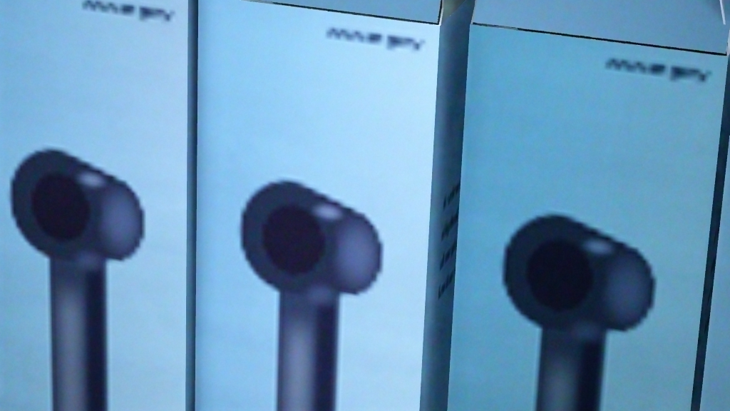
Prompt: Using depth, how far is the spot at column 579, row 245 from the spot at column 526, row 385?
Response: Approx. 0.046 m.

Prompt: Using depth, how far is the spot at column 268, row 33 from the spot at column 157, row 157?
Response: Approx. 0.050 m.

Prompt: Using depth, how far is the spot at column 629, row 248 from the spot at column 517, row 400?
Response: Approx. 0.058 m.

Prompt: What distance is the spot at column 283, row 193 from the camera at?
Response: Approx. 0.583 m.

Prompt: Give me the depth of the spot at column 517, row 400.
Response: Approx. 0.588 m.

